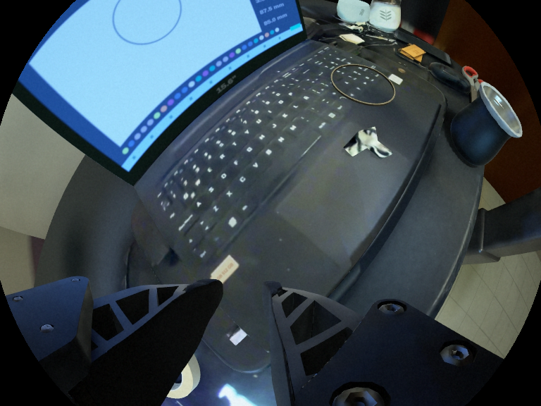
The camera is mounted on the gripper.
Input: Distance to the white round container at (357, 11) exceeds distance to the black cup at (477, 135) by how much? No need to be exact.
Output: by 13 centimeters
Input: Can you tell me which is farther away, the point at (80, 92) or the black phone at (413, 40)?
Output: That would be the black phone at (413, 40).
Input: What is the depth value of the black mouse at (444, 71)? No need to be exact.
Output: That's 19 centimeters.
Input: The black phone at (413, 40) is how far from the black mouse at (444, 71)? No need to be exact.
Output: Estimated: 16 centimeters.
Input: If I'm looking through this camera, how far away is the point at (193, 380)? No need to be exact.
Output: The depth is 13 centimeters.
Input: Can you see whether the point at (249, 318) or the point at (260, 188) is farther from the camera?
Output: It's the point at (260, 188).
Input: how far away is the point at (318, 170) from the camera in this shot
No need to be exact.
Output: It's 17 centimeters away.
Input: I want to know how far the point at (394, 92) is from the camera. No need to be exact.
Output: It's about 18 centimeters away.
